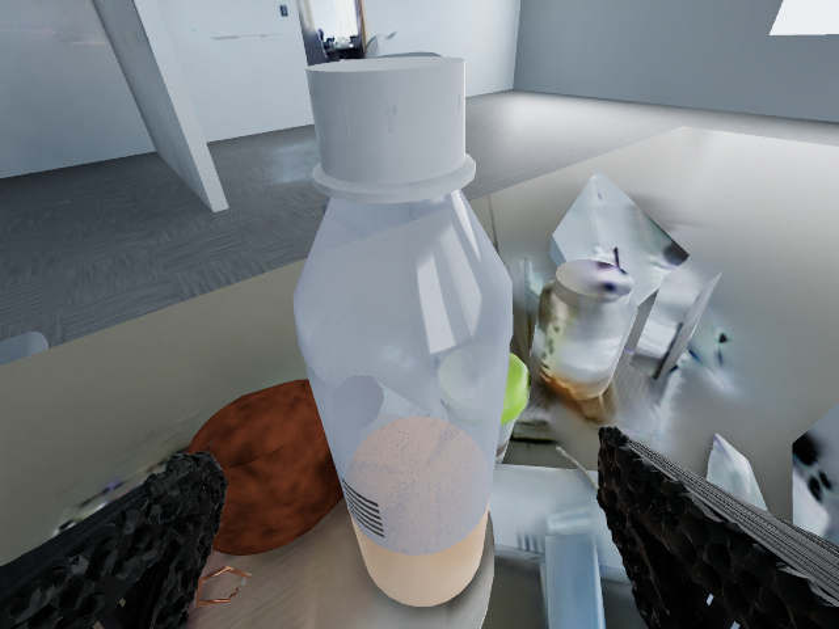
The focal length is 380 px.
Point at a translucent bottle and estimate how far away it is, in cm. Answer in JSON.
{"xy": [438, 350], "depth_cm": 8.6}
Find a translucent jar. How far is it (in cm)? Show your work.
Position in the image: (569, 346)
Opposite edges: (558, 395), (602, 262)
Size in pixels = sqrt((602 - 558)^2 + (395 - 262)^2) = 140 px
Real size: about 16.6 cm
Distance from the camera = focal length * real size / size in pixels = 380 * 16.6 / 140 = 45.1 cm
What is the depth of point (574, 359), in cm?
43.2
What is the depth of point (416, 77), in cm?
6.7
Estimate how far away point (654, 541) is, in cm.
7.7
